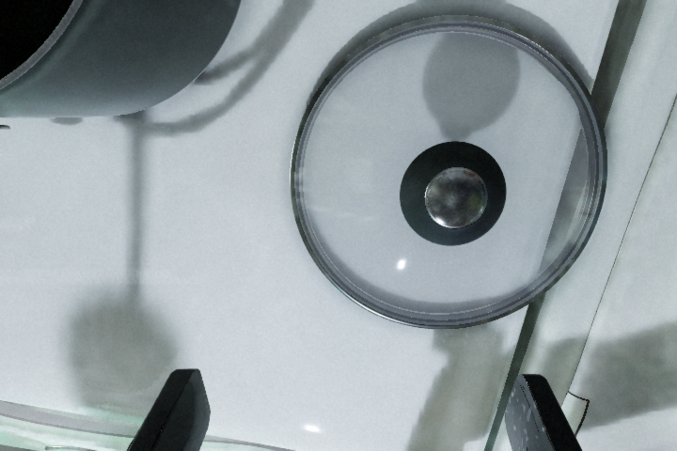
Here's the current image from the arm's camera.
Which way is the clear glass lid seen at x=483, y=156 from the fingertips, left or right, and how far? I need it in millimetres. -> right by 62
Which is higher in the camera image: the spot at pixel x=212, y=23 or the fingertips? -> the spot at pixel x=212, y=23
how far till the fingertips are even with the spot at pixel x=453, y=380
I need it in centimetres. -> 11.1
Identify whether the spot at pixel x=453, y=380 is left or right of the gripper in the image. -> right
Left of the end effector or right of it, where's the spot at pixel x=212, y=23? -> left
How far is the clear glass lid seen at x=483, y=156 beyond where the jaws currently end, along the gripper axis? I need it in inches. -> 3.7
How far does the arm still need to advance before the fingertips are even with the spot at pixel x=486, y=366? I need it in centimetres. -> 11.1
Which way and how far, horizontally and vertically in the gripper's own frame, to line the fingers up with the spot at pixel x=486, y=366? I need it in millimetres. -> right by 90, then down by 120
